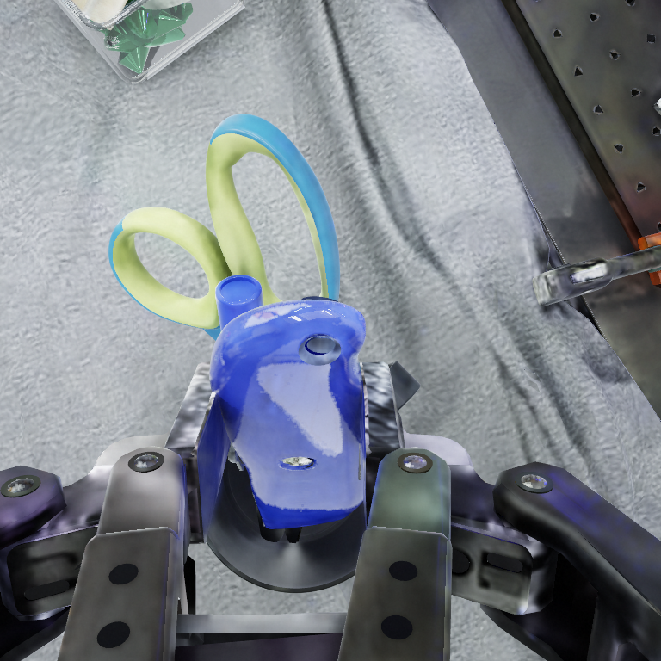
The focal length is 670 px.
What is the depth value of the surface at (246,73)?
The surface at (246,73) sits about 391 mm away.

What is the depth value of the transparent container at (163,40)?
The transparent container at (163,40) sits about 353 mm away.

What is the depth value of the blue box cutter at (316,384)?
The blue box cutter at (316,384) sits about 130 mm away.

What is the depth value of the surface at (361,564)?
The surface at (361,564) sits about 85 mm away.

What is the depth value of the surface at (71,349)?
The surface at (71,349) sits about 363 mm away.

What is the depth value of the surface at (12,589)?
The surface at (12,589) sits about 105 mm away.

